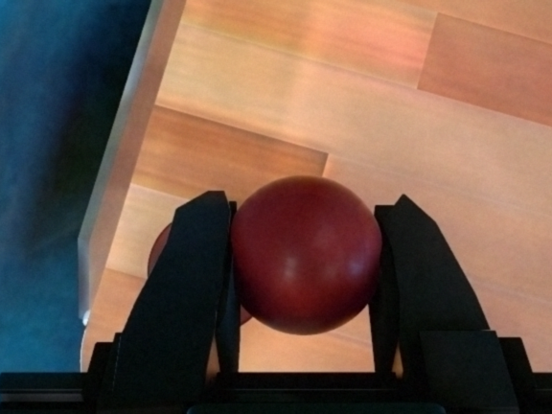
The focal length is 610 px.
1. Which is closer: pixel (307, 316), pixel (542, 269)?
pixel (307, 316)
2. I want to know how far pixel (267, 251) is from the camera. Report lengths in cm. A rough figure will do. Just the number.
11
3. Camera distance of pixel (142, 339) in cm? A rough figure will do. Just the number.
9
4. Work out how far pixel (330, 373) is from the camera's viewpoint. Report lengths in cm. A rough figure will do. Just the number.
10
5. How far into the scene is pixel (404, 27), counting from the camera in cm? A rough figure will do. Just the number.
22
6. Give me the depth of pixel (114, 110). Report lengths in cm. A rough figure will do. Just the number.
33
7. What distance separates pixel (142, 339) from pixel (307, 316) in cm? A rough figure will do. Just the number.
3
